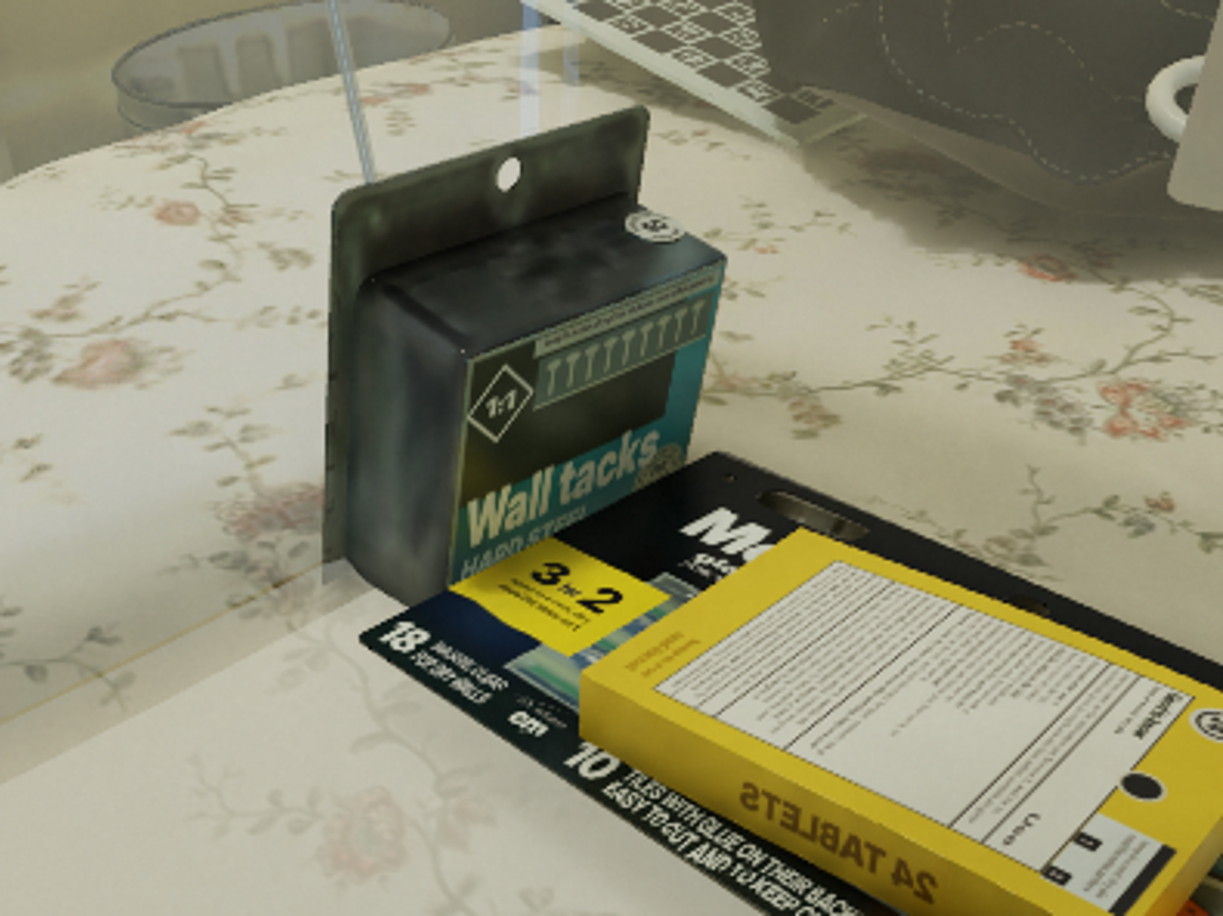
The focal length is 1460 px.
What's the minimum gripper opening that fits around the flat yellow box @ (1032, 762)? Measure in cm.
11.1 cm
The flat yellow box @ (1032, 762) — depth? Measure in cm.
26.6 cm
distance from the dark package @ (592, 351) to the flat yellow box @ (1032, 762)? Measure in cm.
14.1 cm
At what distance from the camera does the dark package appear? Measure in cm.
34.8 cm
